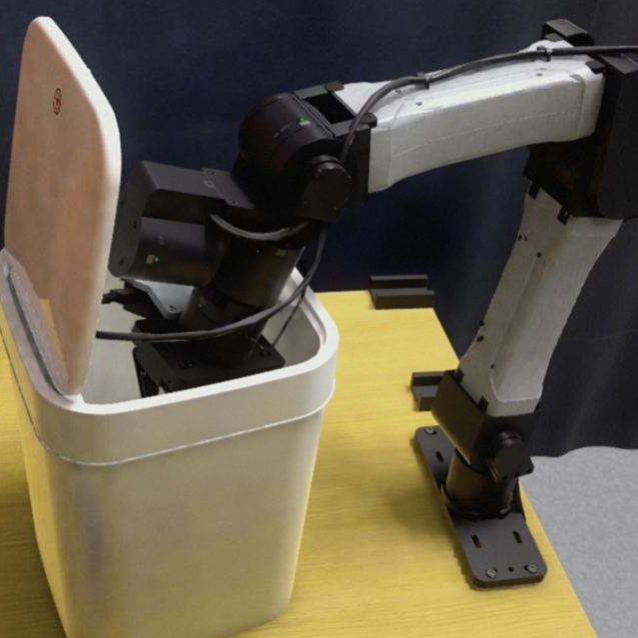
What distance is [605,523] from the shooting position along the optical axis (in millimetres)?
2004

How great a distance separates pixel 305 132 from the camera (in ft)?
2.06

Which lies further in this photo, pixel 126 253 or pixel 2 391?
pixel 2 391

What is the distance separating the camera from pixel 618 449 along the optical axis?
2.18 metres

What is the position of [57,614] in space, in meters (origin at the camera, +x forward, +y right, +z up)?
(0.849, -0.220, -0.249)

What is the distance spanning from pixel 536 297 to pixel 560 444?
1364 mm

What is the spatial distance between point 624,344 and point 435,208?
1.748 feet

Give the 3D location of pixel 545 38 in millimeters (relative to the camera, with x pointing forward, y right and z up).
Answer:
(730, 159, 197)

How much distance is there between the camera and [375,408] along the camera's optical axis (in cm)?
109.4

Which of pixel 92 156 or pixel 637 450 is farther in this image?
pixel 637 450

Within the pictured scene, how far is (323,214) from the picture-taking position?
63.7 cm

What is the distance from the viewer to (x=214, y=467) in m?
0.71

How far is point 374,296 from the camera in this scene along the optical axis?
1.25 meters

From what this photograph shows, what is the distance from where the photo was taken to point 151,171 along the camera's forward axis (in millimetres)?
626

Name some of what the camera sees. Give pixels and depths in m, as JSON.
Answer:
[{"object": "white garbage bin", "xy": [156, 508], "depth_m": 0.708}]

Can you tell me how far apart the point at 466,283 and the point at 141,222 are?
1.26 meters

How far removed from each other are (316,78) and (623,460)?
44.11 inches

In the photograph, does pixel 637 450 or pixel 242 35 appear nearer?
pixel 242 35
